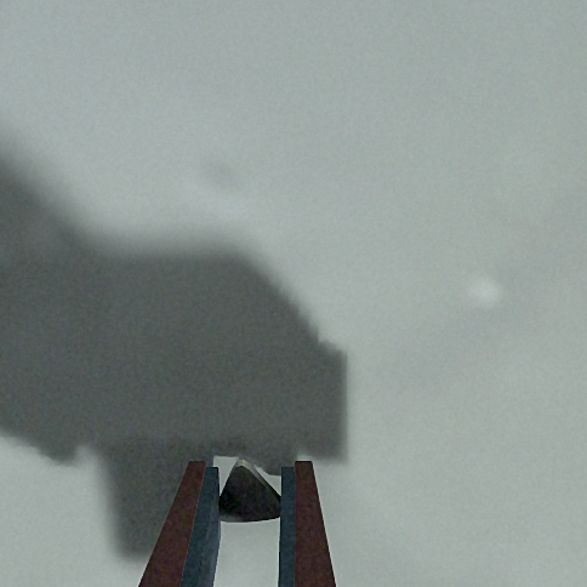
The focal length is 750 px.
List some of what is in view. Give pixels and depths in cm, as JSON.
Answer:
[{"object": "dark grey wedge", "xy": [237, 507], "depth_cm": 17.7}]

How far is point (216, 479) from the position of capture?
17.2cm

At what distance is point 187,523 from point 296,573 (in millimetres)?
27

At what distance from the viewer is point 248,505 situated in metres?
0.176

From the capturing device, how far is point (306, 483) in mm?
168

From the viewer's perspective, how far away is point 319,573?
13.8 centimetres

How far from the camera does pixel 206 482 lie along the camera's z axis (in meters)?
0.170

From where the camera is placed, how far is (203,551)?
146mm

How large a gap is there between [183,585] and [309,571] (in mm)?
23

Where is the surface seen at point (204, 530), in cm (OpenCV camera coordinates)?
(-1.8, 5.0, 15.2)

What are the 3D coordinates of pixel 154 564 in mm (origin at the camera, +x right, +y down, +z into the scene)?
(-26, 52, 140)

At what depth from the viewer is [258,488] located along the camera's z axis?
175 millimetres

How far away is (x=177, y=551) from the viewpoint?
144mm
